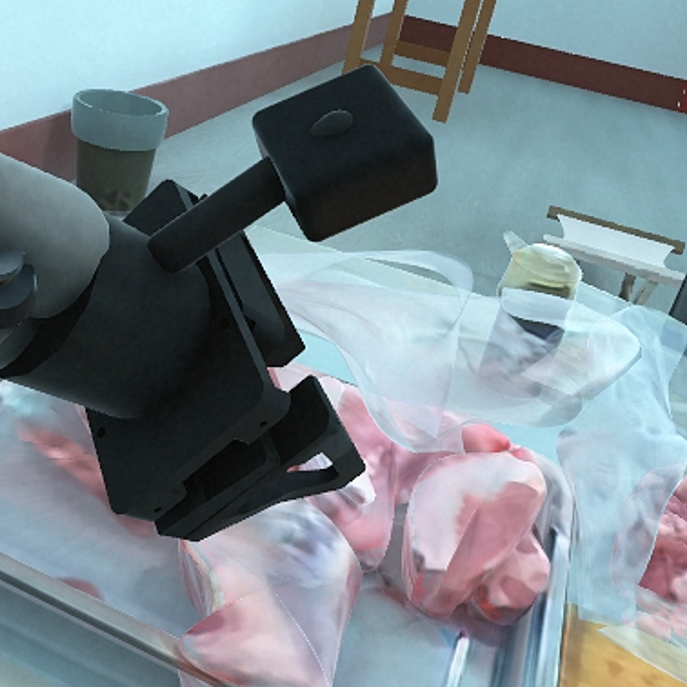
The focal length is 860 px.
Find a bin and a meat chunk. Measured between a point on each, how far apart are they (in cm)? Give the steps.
Bin: at (111, 117), depth ≈ 204.8 cm
Meat chunk: at (462, 517), depth ≈ 51.3 cm
Offset across the image ≈ 72.2 cm
Depth offset = 204.8 − 51.3 = 153.5 cm
Straight-line distance = √(offset across the image² + depth offset²) = √(72.2² + 153.5²) = 169.6 cm
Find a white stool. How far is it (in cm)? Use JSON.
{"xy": [580, 231], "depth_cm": 185.1}
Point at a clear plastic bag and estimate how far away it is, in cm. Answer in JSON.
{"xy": [435, 393], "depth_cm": 47.1}
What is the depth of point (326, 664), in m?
0.422
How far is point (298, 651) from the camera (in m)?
0.411
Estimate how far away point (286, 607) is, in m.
0.434
